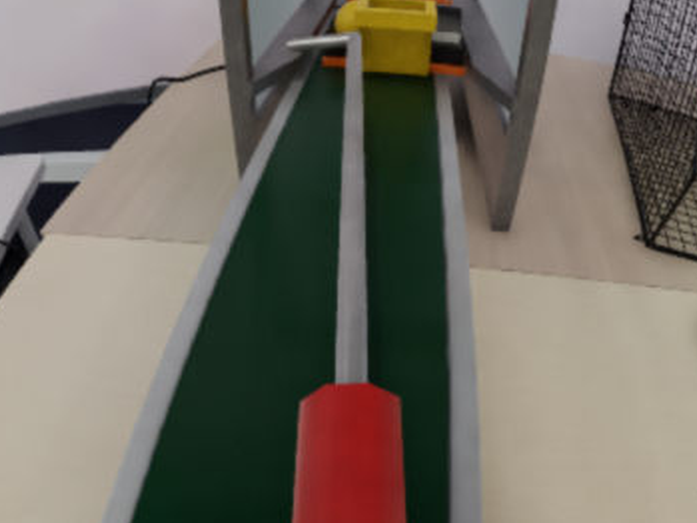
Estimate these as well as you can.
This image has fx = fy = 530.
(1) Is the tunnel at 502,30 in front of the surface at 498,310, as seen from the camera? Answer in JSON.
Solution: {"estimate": false}
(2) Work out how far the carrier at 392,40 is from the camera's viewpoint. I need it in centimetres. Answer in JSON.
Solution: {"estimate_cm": 30.3}
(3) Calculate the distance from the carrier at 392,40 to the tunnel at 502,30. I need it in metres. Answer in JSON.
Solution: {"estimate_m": 0.084}
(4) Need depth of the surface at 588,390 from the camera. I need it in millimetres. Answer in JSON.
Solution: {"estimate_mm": 233}
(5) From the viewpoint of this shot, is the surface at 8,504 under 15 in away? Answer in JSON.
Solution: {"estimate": true}
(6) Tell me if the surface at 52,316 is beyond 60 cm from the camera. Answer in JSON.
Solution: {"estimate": false}
